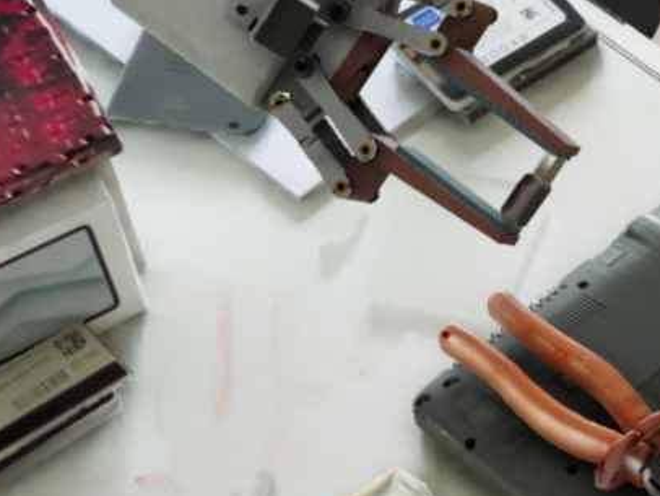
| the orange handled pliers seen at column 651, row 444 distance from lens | 120cm |
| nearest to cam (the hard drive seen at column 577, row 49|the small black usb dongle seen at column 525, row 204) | The small black usb dongle |
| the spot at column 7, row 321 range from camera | 133cm |
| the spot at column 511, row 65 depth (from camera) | 143cm |
